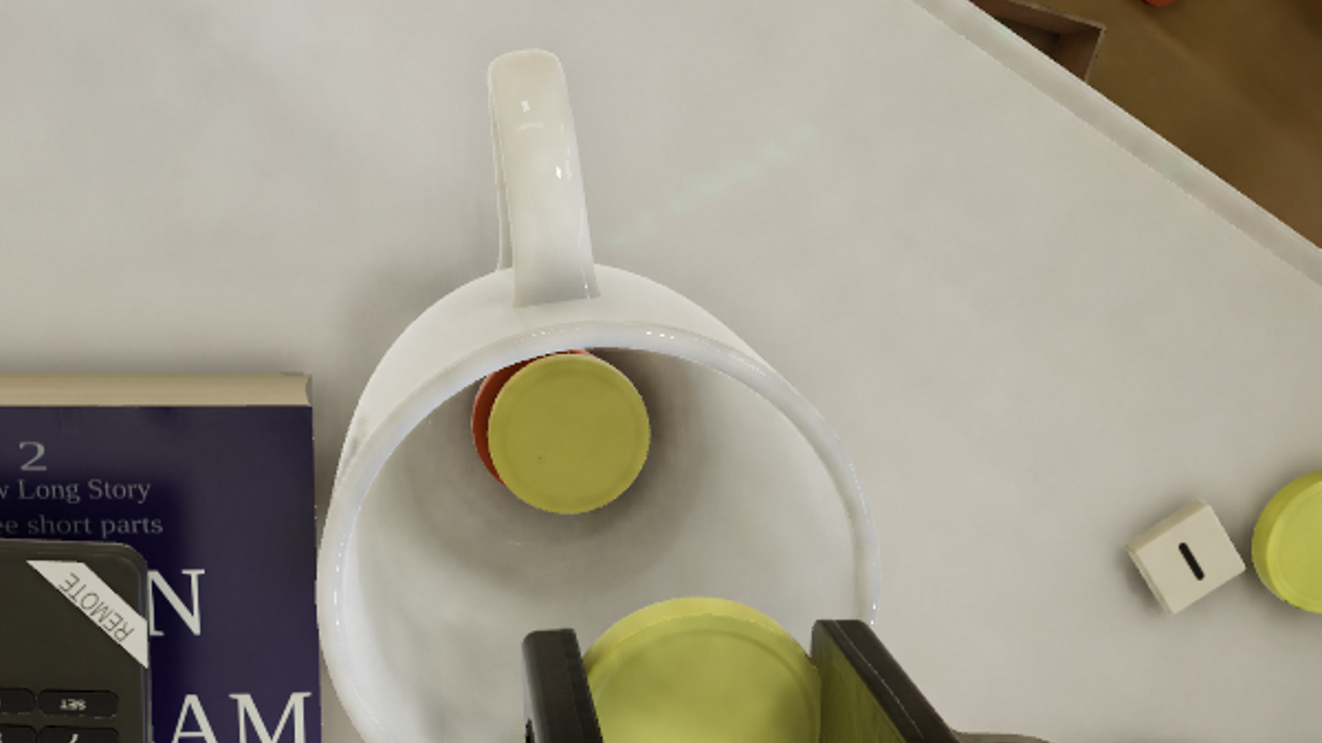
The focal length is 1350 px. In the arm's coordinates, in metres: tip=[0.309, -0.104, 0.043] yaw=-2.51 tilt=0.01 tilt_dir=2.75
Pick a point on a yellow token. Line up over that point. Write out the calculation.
Yellow token: pixel (570, 442)
Where the gripper would land: (588, 449)
Gap right in the image ≈ -0.004 m
Gap up in the image ≈ 0.002 m
Image right, in the arm's axes = (cos(yaw), sin(yaw)) = (cos(-2.51), sin(-2.51)) = (-0.807, -0.590)
Image up, in the arm's axes = (-sin(yaw), cos(yaw)) = (0.590, -0.807)
Move = gap right × image right + gap up × image up = -0.004 × (-0.807, -0.590) + 0.002 × (0.590, -0.807) = (0.004, 0.001) m
Target = tip + move = (0.309, -0.104) + (0.004, 0.001) = (0.313, -0.103) m
Distance to move = √(0.004² + 0.001²) = 0.004 m
Lined up before moving (within 0.02 m)? 0.004 < 0.02, so yes
